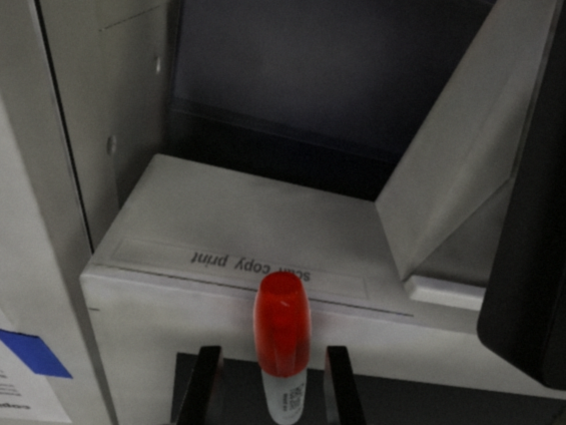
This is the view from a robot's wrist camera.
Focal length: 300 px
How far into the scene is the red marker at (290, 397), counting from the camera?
141 millimetres

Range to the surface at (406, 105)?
236 millimetres

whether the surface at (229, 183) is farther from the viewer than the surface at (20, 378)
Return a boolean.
False

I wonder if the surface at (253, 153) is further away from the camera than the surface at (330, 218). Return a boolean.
True

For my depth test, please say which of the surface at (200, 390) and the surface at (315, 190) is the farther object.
The surface at (315, 190)

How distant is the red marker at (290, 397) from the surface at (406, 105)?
216 millimetres

